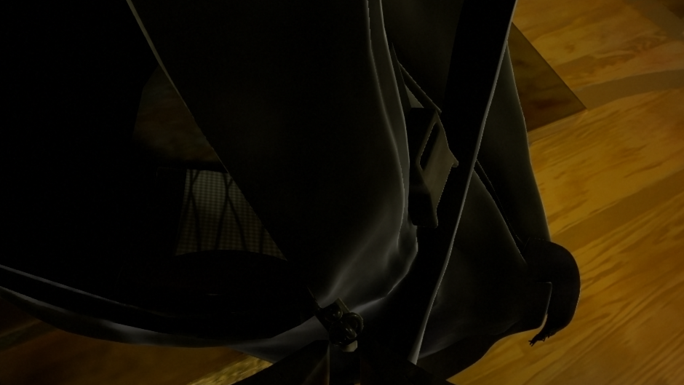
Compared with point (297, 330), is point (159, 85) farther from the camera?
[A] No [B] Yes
B
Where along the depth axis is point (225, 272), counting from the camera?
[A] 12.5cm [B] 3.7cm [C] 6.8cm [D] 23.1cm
D
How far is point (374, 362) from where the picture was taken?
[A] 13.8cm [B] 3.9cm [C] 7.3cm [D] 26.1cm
A
